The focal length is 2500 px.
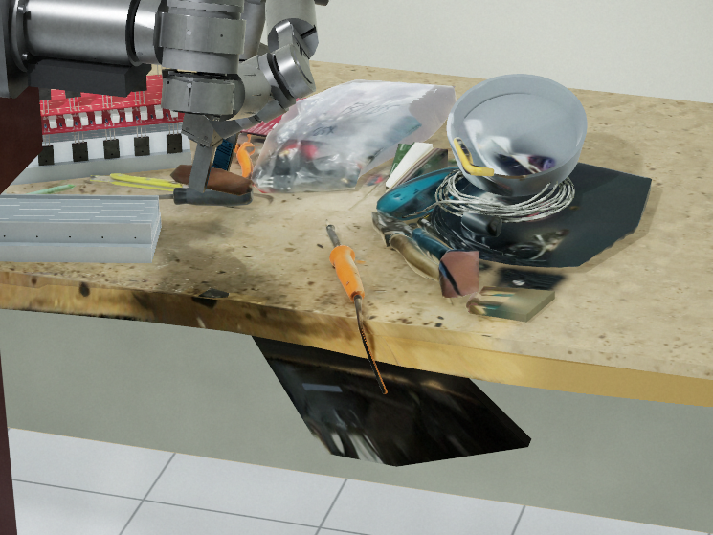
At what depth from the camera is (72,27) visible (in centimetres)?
254.8

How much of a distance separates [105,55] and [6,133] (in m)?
0.182

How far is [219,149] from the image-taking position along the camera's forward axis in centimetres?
322.5

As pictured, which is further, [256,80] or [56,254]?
[56,254]

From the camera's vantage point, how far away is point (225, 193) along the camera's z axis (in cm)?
328.6

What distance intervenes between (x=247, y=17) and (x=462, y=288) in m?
0.424

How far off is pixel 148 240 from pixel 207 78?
2.168 feet

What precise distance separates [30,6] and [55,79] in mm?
81

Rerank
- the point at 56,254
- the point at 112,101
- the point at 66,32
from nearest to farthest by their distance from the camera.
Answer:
the point at 66,32 → the point at 56,254 → the point at 112,101

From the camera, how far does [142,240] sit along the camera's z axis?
316.2cm

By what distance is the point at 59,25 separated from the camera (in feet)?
8.372

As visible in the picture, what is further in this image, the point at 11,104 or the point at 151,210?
the point at 151,210

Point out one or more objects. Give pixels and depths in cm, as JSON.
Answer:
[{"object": "reddish-brown angular block", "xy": [462, 271], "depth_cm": 308.1}, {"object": "orange soldering iron", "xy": [344, 271], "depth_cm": 308.8}, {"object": "grey plastic tub", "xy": [523, 117], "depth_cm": 328.4}, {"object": "olive-beige flat block", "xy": [529, 303], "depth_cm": 303.5}, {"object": "pliers", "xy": [431, 248], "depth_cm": 315.5}, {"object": "reddish-brown flat slab", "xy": [226, 179], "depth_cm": 320.8}]

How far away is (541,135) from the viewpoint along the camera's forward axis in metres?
3.262

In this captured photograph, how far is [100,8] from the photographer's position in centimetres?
254.1

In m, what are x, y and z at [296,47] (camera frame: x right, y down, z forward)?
(-0.069, -0.252, 2.855)

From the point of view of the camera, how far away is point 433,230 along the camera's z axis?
3186 millimetres

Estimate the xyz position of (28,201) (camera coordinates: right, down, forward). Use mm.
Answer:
(-423, -85, 3221)
